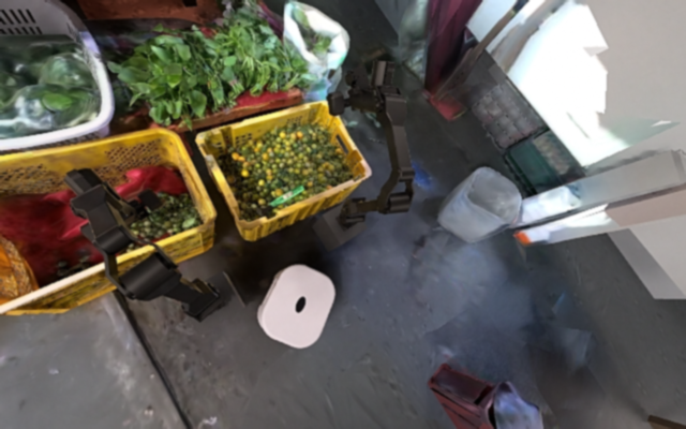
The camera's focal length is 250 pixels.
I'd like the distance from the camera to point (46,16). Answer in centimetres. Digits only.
70.7

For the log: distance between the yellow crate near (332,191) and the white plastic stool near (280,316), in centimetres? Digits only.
46.4

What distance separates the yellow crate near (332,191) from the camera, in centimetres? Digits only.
91.9

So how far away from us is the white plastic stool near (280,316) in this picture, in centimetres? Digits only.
82.8

